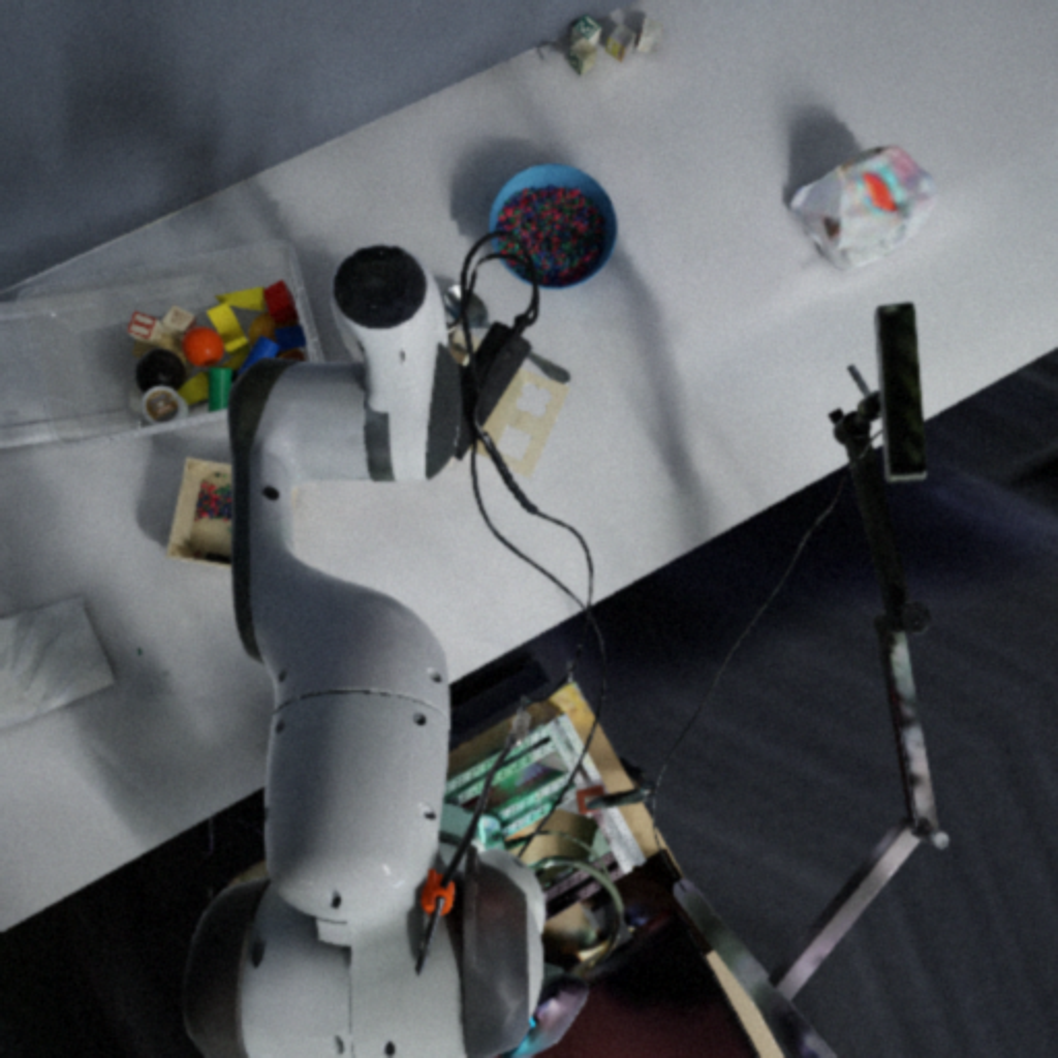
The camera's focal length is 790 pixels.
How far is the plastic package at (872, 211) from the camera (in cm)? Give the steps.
True span ≈ 14.1 cm
Edges: (843, 163), (896, 249)
Span in pixels = √((896 - 843)² + (249 - 163)²) = 101 px
Distance = focal length · true span / span in pixels = 790 · 14.1 / 101 = 110.3 cm
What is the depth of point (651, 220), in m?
1.17
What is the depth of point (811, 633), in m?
2.20
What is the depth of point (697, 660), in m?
2.17
